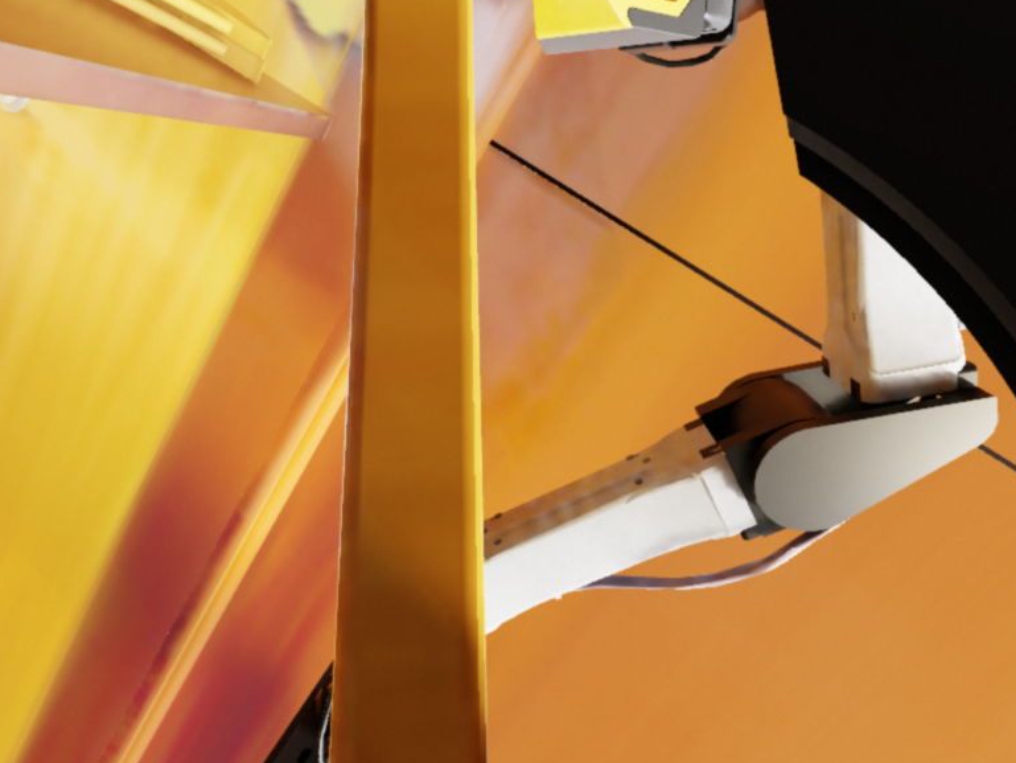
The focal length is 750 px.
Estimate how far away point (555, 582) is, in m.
0.462
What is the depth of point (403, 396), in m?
0.079
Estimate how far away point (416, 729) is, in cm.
6.7
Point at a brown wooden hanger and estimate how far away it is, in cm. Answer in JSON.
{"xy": [385, 652], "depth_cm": 7.0}
